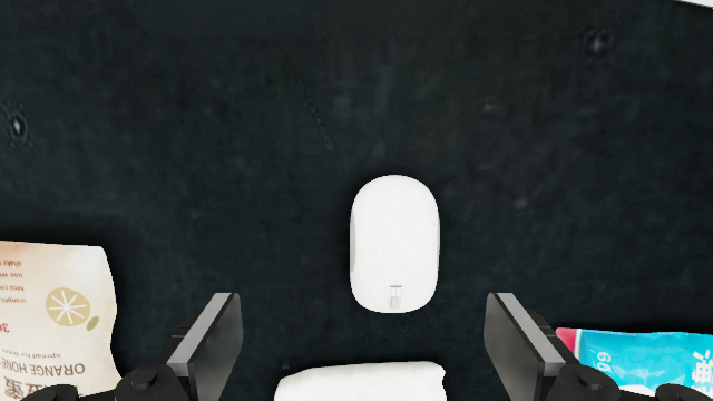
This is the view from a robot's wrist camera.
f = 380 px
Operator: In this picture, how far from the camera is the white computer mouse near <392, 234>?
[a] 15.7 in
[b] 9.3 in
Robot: [b]
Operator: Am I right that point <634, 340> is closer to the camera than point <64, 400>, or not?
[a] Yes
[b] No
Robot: [b]
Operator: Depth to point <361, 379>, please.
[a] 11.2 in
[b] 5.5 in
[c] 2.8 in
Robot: [a]
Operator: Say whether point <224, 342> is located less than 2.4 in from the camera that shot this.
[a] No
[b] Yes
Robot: [a]
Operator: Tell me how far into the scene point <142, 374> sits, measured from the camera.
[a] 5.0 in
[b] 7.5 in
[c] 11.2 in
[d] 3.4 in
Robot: [d]
